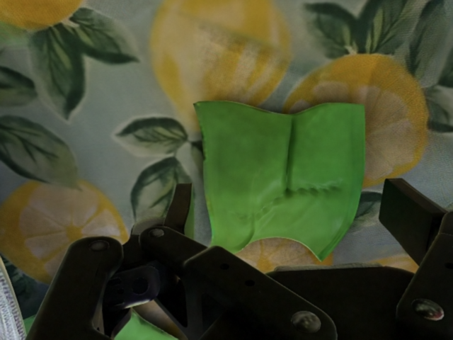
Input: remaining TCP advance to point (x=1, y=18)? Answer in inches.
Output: 1.2 inches
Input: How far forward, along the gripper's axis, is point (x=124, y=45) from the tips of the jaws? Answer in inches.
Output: 1.1 inches
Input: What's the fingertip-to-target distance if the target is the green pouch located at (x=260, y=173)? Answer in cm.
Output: 1.4 centimeters
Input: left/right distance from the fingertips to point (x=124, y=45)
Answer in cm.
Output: 7.6 centimeters left
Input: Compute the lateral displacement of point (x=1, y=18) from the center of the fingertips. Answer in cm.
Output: 13.3 centimeters left
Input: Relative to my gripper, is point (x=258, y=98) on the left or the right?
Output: left
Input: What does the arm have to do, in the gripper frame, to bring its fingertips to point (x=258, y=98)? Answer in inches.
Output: 0.4 inches left; 1.5 inches up; 1.2 inches forward
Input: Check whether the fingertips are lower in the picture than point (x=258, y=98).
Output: yes
